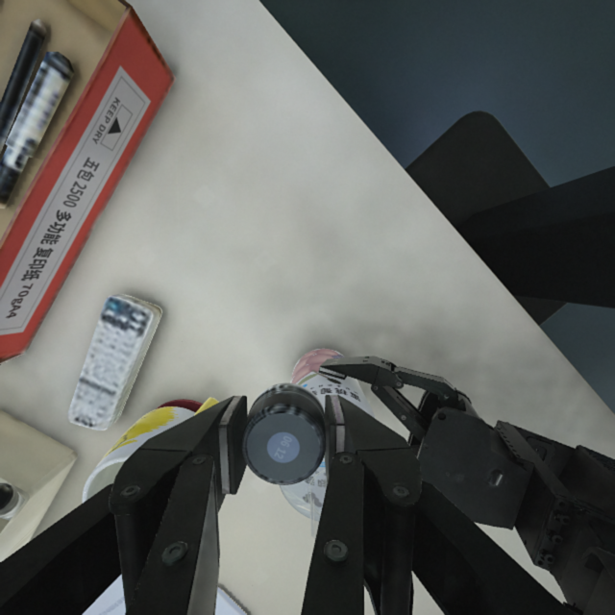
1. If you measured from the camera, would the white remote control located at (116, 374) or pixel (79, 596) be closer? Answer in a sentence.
Of the white remote control located at (116, 374) and pixel (79, 596), the one in front from the camera's view is pixel (79, 596).
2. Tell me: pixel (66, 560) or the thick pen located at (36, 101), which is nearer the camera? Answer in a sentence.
Between the thick pen located at (36, 101) and pixel (66, 560), the nearer to the camera turns out to be pixel (66, 560).
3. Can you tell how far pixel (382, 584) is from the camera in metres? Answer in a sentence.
The distance from the camera to pixel (382, 584) is 0.065 metres.
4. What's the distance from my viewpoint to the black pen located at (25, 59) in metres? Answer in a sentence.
Along the camera's viewing axis, the black pen located at (25, 59) is 0.271 metres out.
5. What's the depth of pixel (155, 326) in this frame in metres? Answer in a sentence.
From the viewpoint of this photo, pixel (155, 326) is 0.301 metres away.
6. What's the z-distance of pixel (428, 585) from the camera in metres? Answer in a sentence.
Looking through the camera, pixel (428, 585) is about 0.065 metres away.
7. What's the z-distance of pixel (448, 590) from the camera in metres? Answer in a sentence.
From where the picture was taken, pixel (448, 590) is about 0.061 metres away.
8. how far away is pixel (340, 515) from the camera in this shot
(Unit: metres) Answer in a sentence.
Pixel (340, 515) lies at roughly 0.058 metres from the camera.
